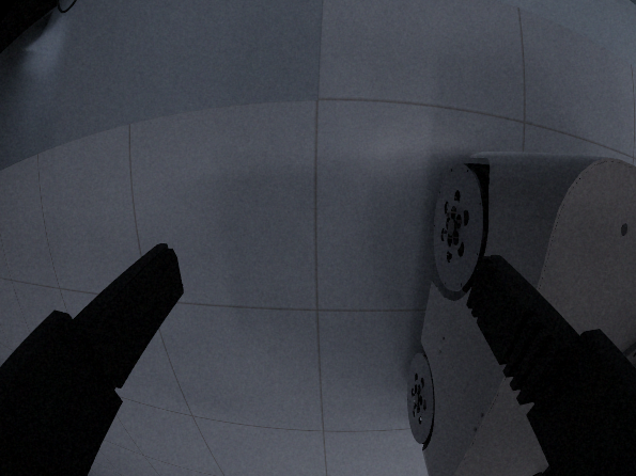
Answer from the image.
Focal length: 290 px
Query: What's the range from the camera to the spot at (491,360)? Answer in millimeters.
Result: 241 mm
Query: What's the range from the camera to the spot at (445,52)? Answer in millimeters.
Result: 419 mm
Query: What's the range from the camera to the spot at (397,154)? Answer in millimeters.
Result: 480 mm
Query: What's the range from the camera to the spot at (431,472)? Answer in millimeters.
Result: 341 mm
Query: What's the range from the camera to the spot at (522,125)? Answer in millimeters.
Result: 437 mm
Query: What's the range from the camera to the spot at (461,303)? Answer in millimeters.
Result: 336 mm
